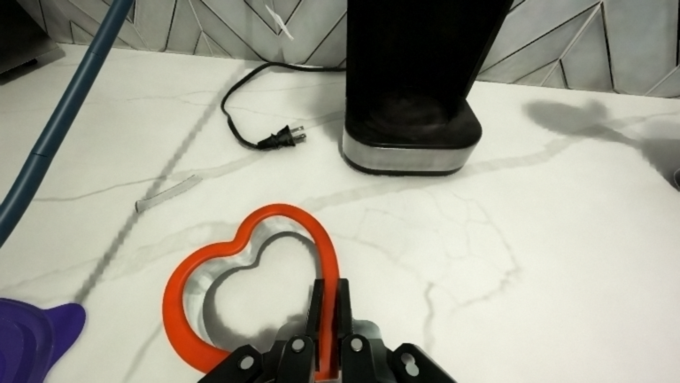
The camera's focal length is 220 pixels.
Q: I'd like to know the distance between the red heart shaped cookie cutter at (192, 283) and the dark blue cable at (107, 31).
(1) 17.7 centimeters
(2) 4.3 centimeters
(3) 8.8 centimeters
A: (1) 17.7 centimeters
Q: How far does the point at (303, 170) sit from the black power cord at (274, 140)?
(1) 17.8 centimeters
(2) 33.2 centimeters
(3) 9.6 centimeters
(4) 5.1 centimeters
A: (4) 5.1 centimeters
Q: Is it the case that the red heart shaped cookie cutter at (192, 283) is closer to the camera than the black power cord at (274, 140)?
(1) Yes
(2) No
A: (1) Yes
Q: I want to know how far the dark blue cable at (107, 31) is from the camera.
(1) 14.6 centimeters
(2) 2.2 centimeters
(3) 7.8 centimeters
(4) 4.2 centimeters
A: (1) 14.6 centimeters
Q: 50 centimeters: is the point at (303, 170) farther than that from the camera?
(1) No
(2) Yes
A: (1) No
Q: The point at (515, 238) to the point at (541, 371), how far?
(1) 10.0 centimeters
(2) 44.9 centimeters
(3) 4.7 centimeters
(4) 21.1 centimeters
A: (1) 10.0 centimeters
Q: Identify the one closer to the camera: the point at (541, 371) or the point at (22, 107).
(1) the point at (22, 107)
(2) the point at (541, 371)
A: (2) the point at (541, 371)
